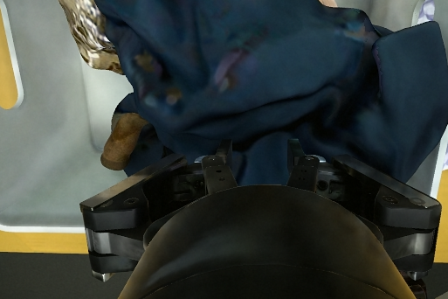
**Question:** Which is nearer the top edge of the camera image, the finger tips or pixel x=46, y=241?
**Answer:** The finger tips are closer to the top edge than pixel x=46, y=241.

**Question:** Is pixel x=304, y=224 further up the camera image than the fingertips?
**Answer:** No.

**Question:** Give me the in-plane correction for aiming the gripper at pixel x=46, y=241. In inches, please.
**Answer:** That's 12.6 inches left and 8.2 inches down.

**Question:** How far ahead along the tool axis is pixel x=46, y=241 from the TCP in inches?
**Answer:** Still 7.5 inches.

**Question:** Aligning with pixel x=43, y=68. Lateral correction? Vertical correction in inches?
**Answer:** It needs 8.9 inches left and 2.1 inches up.

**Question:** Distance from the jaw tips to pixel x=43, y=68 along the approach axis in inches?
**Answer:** 4.4 inches ahead.

